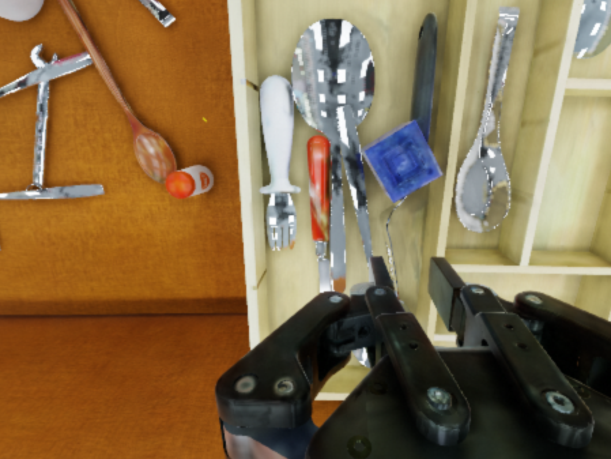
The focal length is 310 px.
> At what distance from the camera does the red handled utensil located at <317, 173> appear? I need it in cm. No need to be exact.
About 24 centimeters
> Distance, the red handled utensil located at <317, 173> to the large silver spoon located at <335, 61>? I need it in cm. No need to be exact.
About 8 centimeters
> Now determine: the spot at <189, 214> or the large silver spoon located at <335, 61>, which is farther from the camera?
The spot at <189, 214>
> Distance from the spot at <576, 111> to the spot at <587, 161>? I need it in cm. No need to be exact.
About 4 centimeters
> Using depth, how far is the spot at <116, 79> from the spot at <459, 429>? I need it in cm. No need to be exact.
About 44 centimeters
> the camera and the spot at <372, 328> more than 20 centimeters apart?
No
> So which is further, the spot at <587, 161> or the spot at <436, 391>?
The spot at <587, 161>
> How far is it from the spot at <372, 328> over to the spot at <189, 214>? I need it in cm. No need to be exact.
About 33 centimeters
